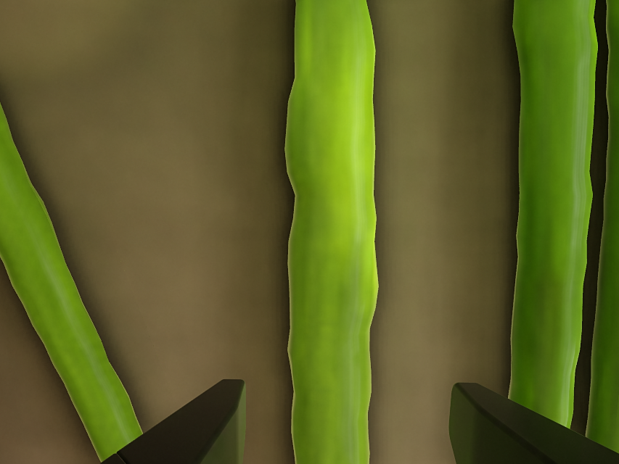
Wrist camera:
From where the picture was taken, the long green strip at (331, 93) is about 0.133 m away.
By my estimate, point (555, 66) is 0.136 m from the camera.
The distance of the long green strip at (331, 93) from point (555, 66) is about 0.051 m.
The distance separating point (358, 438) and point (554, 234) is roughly 0.067 m.
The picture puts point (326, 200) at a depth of 0.137 m.
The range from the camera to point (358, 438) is 0.146 m.
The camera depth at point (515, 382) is 0.153 m.
